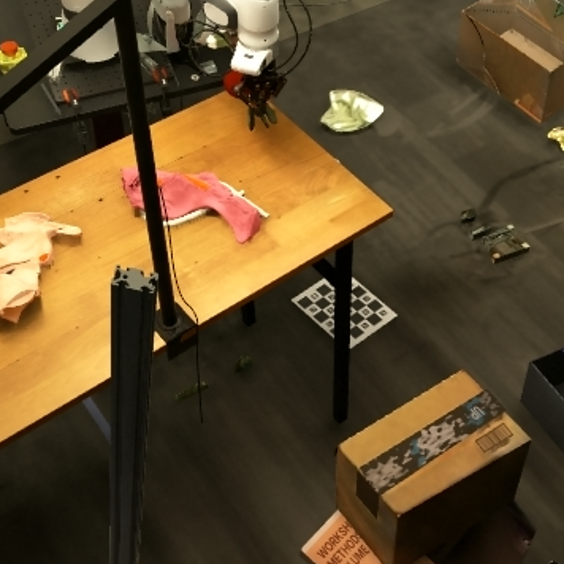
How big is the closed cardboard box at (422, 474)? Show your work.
True size ≈ 41.3 cm
Edges: (348, 521), (511, 419)
Apparent size = √((511 − 348)² + (521 − 419)²) = 192 px
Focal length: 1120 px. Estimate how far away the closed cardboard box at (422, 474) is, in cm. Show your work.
Depth = focal length × true size ÷ apparent size = 1120 × 41.3 ÷ 192 = 240.9 cm
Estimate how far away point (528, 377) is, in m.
3.246
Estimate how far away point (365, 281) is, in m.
3.637
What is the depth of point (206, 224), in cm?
256.7
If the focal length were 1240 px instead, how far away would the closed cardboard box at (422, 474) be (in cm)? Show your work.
Depth = focal length × true size ÷ apparent size = 1240 × 41.3 ÷ 192 = 266.7 cm
